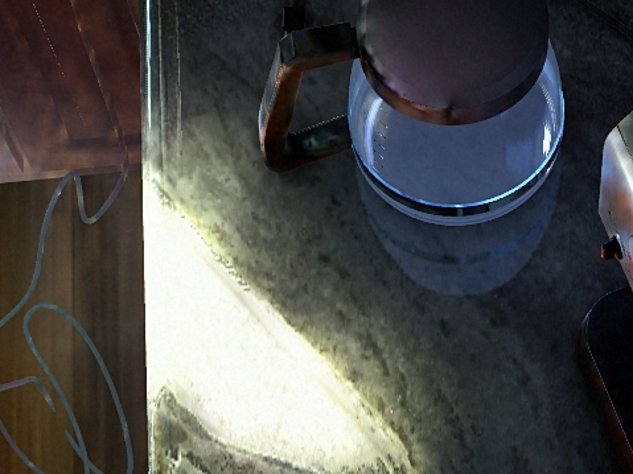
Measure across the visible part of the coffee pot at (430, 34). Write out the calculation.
Real span ≈ 12.8 cm
Edges: (356, 34), (548, 34)
Span in the image = 548 - 356 = 192 px
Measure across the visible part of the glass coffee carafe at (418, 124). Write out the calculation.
Real span ≈ 21.5 cm
Edges: (259, 112), (561, 136)
Span in the image = √((561 - 259)² + (136 - 112)²) = 303 px
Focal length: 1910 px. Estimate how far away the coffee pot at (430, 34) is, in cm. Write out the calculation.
Depth = focal length · real span / span in the image = 1910 · 12.8 / 192 = 127.3 cm
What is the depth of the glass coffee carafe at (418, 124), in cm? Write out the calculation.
Depth = focal length · real span / span in the image = 1910 · 21.5 / 303 = 135.5 cm
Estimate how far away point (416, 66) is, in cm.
126.1
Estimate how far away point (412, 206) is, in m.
1.373
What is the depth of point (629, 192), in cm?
105.5
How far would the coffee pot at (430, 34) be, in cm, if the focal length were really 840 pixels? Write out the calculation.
Depth = focal length · real span / span in the image = 840 · 12.8 / 192 = 56.0 cm
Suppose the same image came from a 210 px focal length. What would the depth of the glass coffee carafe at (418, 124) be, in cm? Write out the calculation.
Depth = focal length · real span / span in the image = 210 · 21.5 / 303 = 14.9 cm
